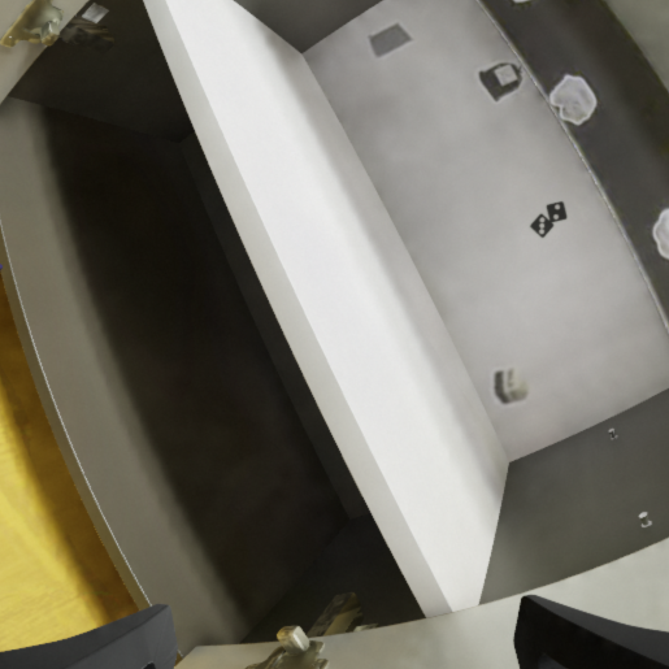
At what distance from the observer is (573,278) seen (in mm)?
466

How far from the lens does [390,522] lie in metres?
0.26

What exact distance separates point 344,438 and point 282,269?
0.09 meters

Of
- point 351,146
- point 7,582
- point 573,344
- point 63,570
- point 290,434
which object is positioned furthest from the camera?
point 290,434

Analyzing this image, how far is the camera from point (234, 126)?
28.2 cm

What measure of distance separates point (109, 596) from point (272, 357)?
32.4cm

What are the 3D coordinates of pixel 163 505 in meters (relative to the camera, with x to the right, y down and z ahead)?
(-0.132, 0.136, 0.371)

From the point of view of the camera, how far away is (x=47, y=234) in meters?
0.37

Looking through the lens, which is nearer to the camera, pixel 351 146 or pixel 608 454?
pixel 608 454

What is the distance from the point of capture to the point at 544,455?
1.562 feet

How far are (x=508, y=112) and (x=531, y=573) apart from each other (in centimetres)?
42.2

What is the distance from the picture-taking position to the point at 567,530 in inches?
12.32

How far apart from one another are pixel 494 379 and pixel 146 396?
33.6 centimetres

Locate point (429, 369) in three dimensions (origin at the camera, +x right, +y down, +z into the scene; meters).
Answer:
(0.075, 0.029, 0.404)

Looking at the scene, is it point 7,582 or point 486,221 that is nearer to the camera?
point 7,582

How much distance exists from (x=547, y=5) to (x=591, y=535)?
0.49 m

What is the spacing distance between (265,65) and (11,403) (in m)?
0.39

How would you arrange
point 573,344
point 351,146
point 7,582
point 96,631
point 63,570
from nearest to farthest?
point 96,631 → point 7,582 → point 63,570 → point 573,344 → point 351,146

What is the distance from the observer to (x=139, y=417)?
0.39 meters

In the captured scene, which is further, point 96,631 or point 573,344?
point 573,344

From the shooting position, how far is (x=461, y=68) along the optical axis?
476 mm

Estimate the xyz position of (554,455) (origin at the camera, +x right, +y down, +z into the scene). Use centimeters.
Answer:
(21.3, 12.2, 46.2)

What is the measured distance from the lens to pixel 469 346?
1.691 ft
